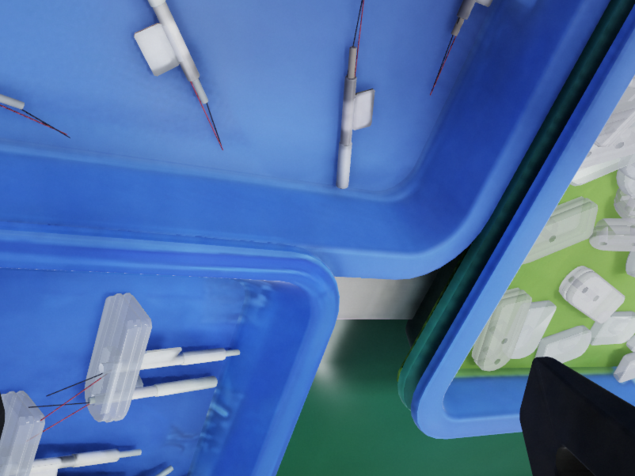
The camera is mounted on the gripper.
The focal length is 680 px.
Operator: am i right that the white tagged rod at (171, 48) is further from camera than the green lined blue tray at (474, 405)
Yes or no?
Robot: No
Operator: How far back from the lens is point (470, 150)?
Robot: 283 millimetres
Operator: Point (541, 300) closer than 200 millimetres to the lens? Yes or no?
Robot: No
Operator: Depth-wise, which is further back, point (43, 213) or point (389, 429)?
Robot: Point (389, 429)
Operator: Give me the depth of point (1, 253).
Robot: 193 millimetres
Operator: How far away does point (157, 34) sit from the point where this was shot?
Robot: 211 millimetres
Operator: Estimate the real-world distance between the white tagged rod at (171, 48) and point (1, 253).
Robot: 82 millimetres
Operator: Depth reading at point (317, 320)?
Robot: 268 millimetres
